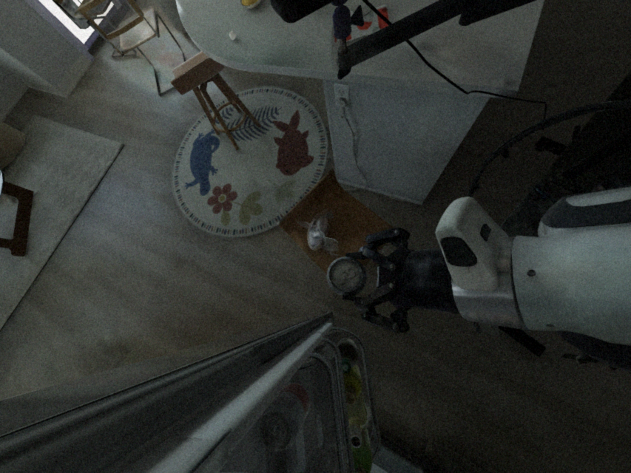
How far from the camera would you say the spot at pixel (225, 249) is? Estimated at 177.7 centimeters.
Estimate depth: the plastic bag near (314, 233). The plastic bag near (314, 233) sits about 85.1 centimeters away.
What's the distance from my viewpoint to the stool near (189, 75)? Roughly 137.8 centimeters.
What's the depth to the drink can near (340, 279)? Estimated at 37.8 centimeters.
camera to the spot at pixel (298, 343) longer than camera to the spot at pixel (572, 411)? No
